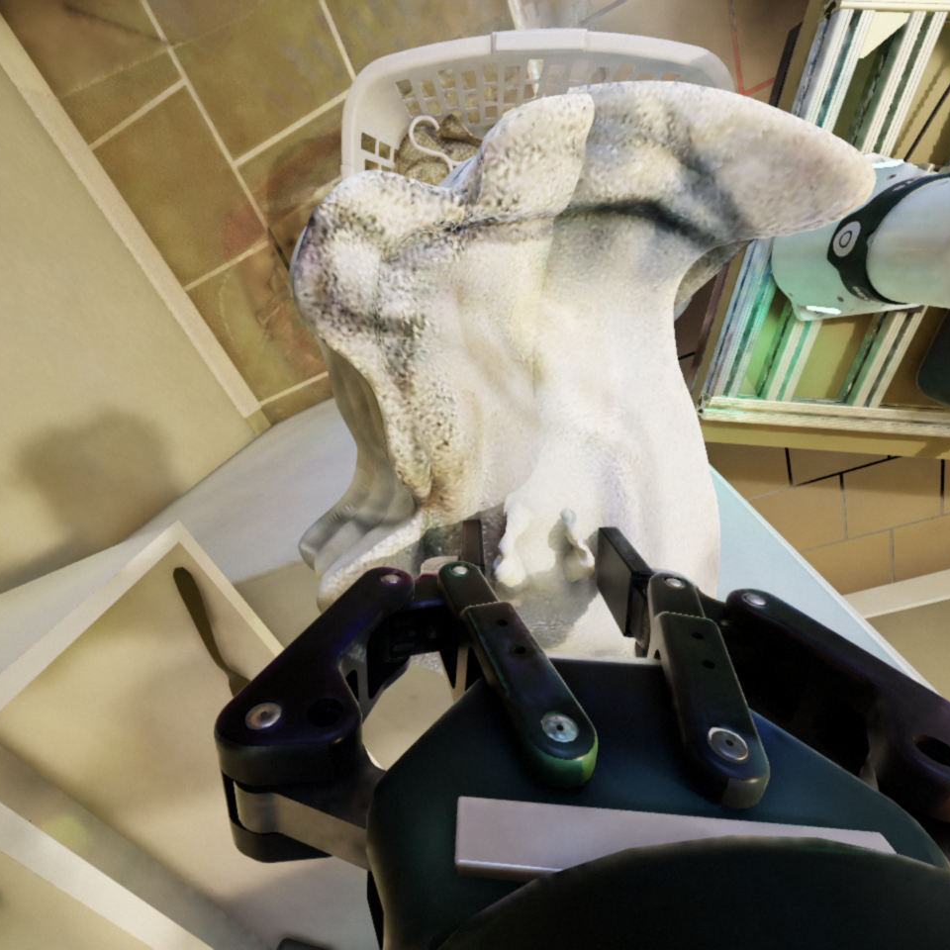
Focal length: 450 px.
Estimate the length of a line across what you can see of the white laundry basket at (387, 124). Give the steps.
Real size ~ 49.9 cm
Opposite edges: (341, 124), (686, 44)
Size in pixels = sqrt((686 - 341)**2 + (124 - 44)**2) = 354 px
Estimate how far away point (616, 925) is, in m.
0.035
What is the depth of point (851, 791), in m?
0.071
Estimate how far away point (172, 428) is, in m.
0.904
